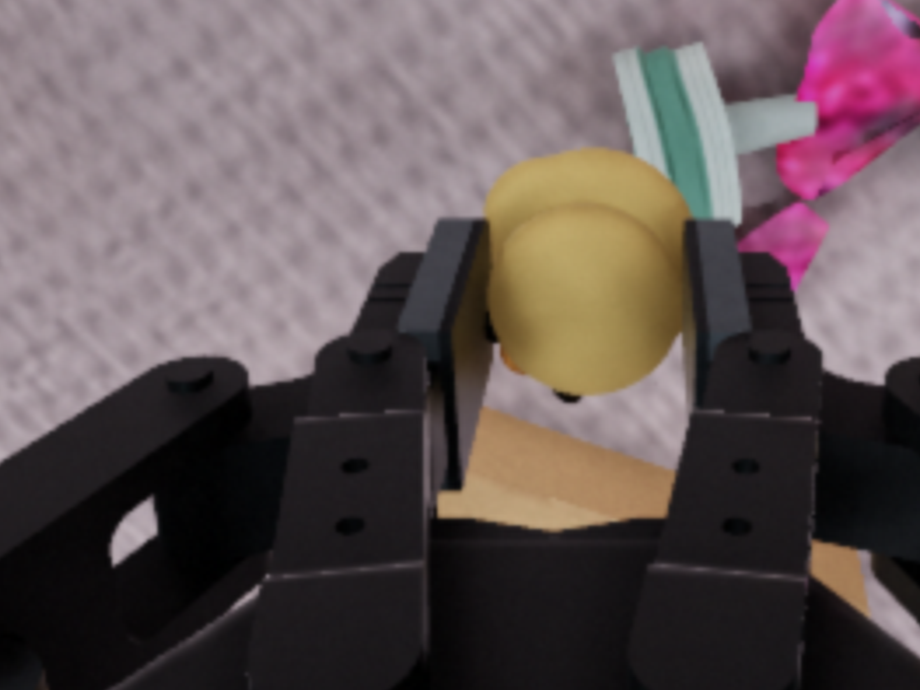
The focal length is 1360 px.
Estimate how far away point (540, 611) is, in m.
0.11
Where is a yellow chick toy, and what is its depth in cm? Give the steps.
Location: (589, 218)
Edges: (587, 147), (587, 394)
Size in the image = 394 − 147 = 247 px
Real size ≈ 3.6 cm
Distance from the camera = focal length × real size / size in the image = 1360 × 3.6 / 247 = 19.8 cm
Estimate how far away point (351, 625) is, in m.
0.10
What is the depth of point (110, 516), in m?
0.13
